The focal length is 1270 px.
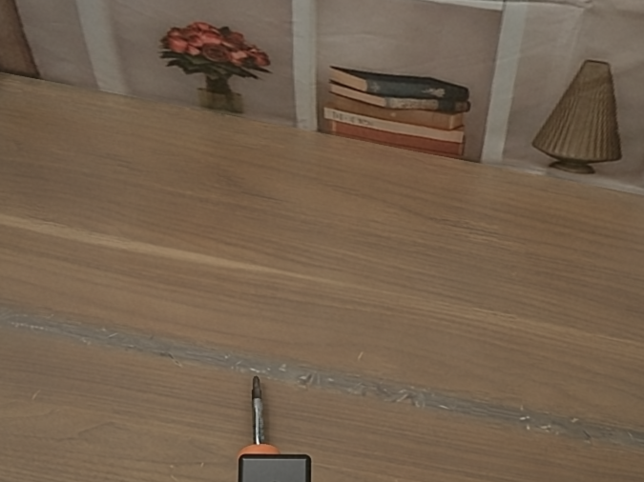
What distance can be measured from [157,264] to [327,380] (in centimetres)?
18.2

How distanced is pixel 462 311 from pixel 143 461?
29.1 cm

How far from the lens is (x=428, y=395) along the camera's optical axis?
994 mm

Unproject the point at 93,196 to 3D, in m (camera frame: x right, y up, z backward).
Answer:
(-0.198, 0.038, -1.114)

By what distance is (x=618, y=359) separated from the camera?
102.6cm

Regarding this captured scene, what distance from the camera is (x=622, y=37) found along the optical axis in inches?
40.14

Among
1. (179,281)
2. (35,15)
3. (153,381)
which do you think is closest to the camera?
(153,381)

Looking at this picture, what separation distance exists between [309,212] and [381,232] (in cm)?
6.6

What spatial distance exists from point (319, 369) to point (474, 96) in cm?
28.0

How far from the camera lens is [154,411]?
973 mm

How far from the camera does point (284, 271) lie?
1.070 m

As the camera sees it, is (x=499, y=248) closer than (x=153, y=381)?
No

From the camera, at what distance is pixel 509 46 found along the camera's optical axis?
104.8 cm

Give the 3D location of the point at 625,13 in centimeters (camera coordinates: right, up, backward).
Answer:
(24.1, 18.1, -100.3)

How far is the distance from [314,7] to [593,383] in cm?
38.5

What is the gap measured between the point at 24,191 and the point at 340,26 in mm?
310

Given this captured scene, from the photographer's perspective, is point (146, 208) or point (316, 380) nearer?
point (316, 380)

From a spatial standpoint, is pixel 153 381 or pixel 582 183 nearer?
pixel 153 381

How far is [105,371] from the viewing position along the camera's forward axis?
3.267ft

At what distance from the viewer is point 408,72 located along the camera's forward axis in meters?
1.089

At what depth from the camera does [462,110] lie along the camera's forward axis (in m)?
1.114

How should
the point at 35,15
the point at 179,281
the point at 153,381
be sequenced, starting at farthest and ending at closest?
the point at 35,15
the point at 179,281
the point at 153,381

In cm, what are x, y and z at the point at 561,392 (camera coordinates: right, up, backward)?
(19.1, -12.2, -100.2)
